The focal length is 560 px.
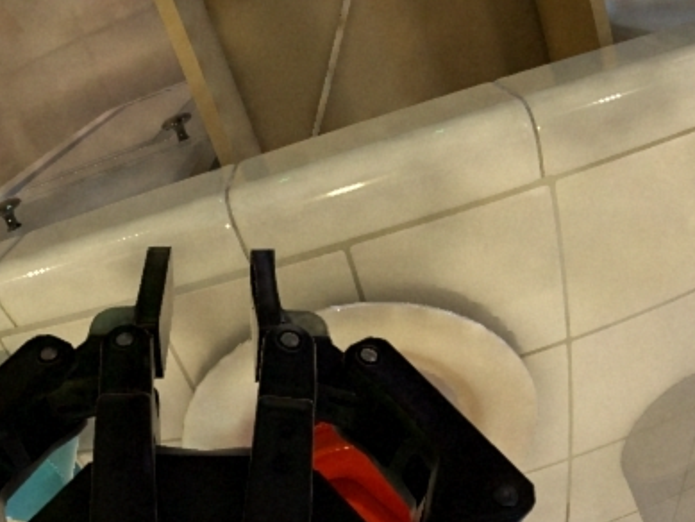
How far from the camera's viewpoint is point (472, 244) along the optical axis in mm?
290

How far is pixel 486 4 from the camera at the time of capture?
16.15 inches

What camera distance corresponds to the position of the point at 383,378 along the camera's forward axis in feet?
0.426

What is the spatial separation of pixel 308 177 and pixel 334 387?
0.153m

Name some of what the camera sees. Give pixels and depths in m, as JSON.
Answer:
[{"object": "drawer", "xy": [490, 2], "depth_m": 0.410}]

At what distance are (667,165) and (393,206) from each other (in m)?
0.157

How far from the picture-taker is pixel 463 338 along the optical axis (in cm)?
29.0

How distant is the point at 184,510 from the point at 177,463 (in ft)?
0.037

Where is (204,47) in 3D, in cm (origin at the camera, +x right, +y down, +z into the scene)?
(-9.4, -14.4, 35.3)

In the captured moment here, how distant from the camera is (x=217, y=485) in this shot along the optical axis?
10.3cm

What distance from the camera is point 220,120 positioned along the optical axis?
342 mm

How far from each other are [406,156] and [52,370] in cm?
19.3

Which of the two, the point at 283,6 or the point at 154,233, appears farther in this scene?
the point at 283,6

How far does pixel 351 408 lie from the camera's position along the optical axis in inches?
5.37

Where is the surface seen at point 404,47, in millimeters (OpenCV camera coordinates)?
(50, -165, 422)

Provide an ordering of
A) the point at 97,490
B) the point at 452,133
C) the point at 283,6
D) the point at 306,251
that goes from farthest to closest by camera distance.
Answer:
1. the point at 283,6
2. the point at 306,251
3. the point at 452,133
4. the point at 97,490

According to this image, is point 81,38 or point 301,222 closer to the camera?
point 301,222

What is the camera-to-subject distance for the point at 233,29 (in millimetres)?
406
